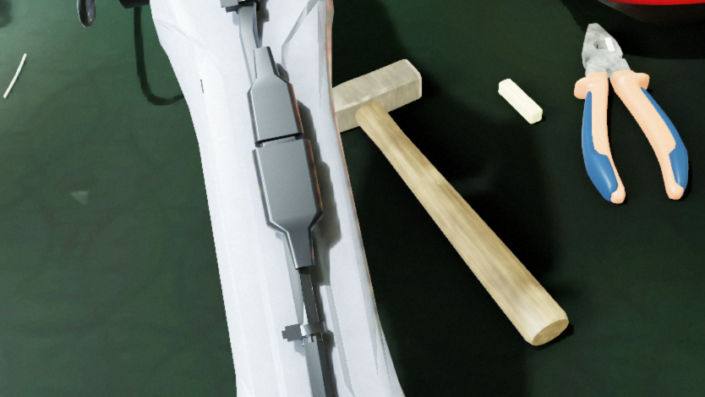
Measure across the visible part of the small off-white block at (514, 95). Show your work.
Real size: about 4.0 cm
Edges: (500, 82), (540, 120)
Size in pixels = sqrt((540 - 500)^2 + (120 - 82)^2) = 55 px
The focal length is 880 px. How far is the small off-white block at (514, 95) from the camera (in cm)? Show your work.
Distance = focal length * real size / size in pixels = 880 * 4.0 / 55 = 64.0 cm
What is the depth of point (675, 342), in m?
0.468
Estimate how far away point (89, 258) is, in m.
0.554
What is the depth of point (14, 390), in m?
0.493
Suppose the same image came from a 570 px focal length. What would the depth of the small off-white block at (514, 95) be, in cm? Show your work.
Distance = focal length * real size / size in pixels = 570 * 4.0 / 55 = 41.5 cm
